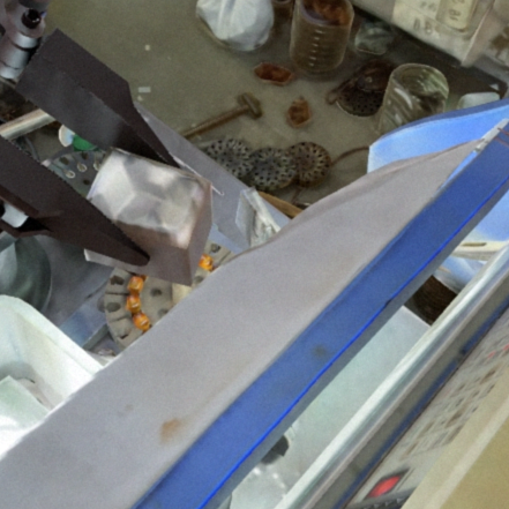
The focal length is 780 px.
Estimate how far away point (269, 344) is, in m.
0.392
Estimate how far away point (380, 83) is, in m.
1.979
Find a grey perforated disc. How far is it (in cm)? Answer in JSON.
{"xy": [282, 167], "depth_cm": 180.8}
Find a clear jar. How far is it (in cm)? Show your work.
Location: (322, 49)
Opposite edges: (292, 24), (348, 37)
Size in pixels = √((348 − 292)² + (37 − 24)²) = 57 px
Real size ≈ 14.2 cm
Depth = focal length × real size ÷ size in pixels = 780 × 14.2 ÷ 57 = 194.3 cm
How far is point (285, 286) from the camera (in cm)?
42.3
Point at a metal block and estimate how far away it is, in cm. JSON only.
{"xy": [125, 181], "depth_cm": 22.9}
